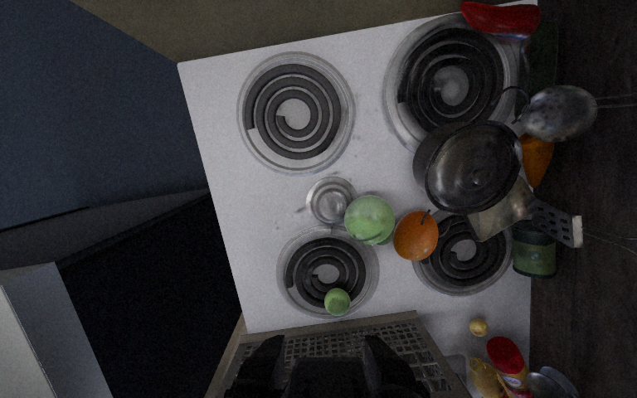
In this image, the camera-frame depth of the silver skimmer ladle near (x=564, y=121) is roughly 21.5 cm.
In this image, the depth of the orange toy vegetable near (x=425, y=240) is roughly 25.0 cm.
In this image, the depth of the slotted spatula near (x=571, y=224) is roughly 21.7 cm.
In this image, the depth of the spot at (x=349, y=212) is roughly 25.6 cm.
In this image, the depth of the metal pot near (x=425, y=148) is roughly 24.6 cm.
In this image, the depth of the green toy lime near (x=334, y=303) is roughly 27.0 cm.
